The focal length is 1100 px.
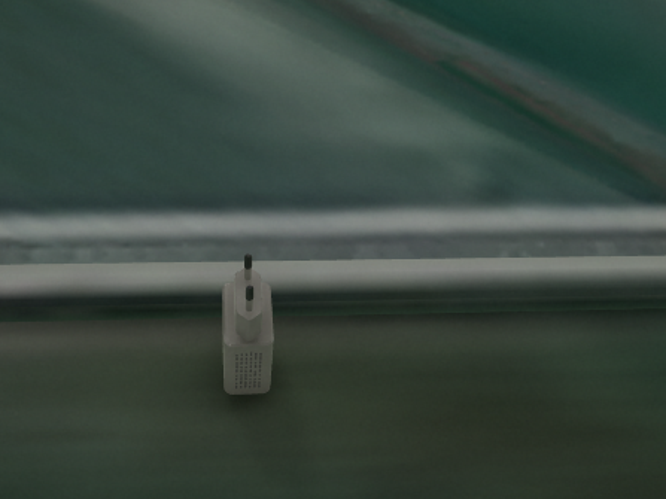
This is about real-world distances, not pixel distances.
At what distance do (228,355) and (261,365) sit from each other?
20 millimetres

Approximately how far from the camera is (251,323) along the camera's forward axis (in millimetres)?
538

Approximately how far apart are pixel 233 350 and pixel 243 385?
3.6cm

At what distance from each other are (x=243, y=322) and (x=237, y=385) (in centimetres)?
5.6

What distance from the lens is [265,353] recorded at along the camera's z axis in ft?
1.830

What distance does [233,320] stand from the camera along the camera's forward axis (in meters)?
0.557

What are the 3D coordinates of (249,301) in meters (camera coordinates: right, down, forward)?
(-0.040, 0.025, 0.533)

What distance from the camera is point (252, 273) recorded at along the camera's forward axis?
1.816 feet

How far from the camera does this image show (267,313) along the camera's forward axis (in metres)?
0.562

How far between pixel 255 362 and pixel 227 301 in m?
0.035

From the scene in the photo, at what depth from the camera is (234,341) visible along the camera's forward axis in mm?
550

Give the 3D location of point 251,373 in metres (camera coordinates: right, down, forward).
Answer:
(-0.043, 0.065, 0.572)

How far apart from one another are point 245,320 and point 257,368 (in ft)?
0.136

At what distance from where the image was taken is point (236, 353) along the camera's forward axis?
555 millimetres

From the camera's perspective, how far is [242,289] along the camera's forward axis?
547mm

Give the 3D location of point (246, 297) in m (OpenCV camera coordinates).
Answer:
(-0.042, 0.023, 0.530)

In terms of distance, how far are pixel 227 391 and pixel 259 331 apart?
5.4cm

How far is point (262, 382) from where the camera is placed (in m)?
0.581
